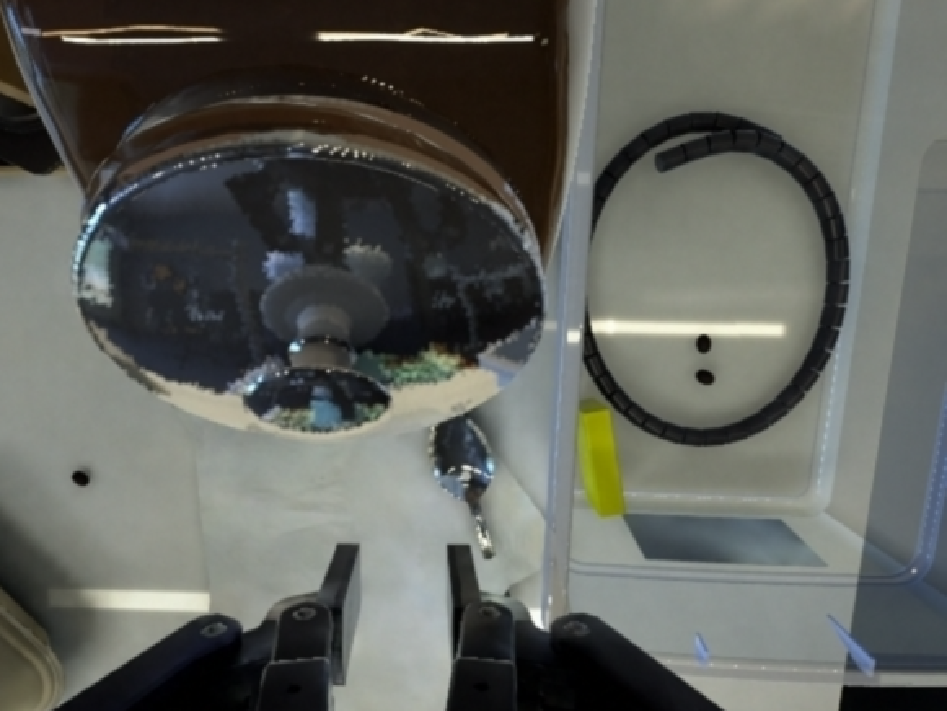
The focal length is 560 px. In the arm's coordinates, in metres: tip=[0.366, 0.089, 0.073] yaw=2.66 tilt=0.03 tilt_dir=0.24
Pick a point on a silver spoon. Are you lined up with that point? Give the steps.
Silver spoon: pixel (447, 450)
Where the gripper would land: (420, 437)
Error right in the image ≈ 0.016 m
Error up in the image ≈ -0.006 m
Image right, in the arm's axes = (cos(yaw), sin(yaw)) = (cos(2.66), sin(2.66)) = (-0.886, 0.463)
Image up, in the arm's axes = (-sin(yaw), cos(yaw)) = (-0.463, -0.886)
Move = error right × image right + error up × image up = 0.016 × (-0.886, 0.463) + (-0.006) × (-0.463, -0.886) = (-0.011, 0.013) m
Target = tip + move = (0.366, 0.089) + (-0.011, 0.013) = (0.355, 0.102) m
Length of the move = √((-0.011)² + 0.013²) = 0.017 m
Lined up (within 0.02 m)? 0.017 < 0.02, so yes
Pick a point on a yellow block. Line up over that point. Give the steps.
Yellow block: pixel (589, 439)
Where the gripper would land: (420, 437)
Error right in the image ≈ 0.088 m
Error up in the image ≈ 0.008 m
Image right, in the arm's axes = (cos(yaw), sin(yaw)) = (cos(2.66), sin(2.66)) = (-0.886, 0.463)
Image up, in the arm's axes = (-sin(yaw), cos(yaw)) = (-0.463, -0.886)
Move = error right × image right + error up × image up = 0.088 × (-0.886, 0.463) + 0.008 × (-0.463, -0.886) = (-0.082, 0.034) m
Target = tip + move = (0.366, 0.089) + (-0.082, 0.034) = (0.284, 0.123) m
Length of the move = √((-0.082)² + 0.034²) = 0.089 m
Already lined up (within 0.02 m)? 0.089 ≥ 0.02, so no
